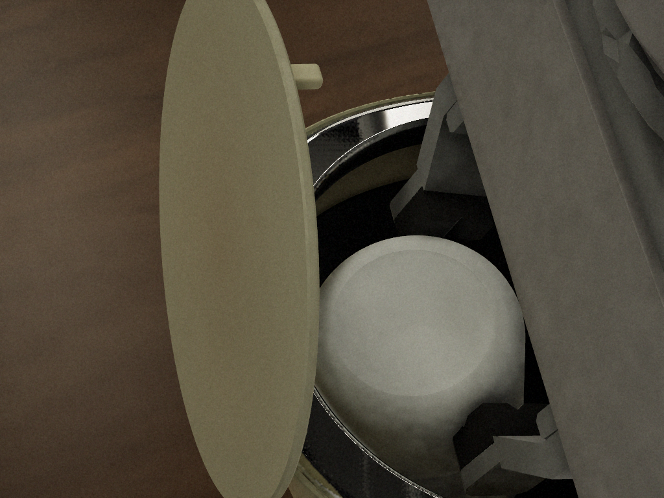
Along the camera's viewing axis, the spot at (80, 287) is 0.494 metres out.
The vector from the spot at (119, 30) to the spot at (565, 366) has a length of 0.332 metres.
The photo places the spot at (655, 409) at a depth of 0.241 metres.
The distance from the camera to the spot at (450, 324) is 0.315 metres.
The distance from the camera to the spot at (438, 260) is 0.322 metres.
The spot at (119, 30) and the spot at (565, 366) differ in depth, and the closer of them is the spot at (565, 366).
The vector from the spot at (438, 260) to the spot at (80, 287) has a length of 0.206 metres.
Relative to the camera, the spot at (642, 34) sits at a depth of 0.214 metres.
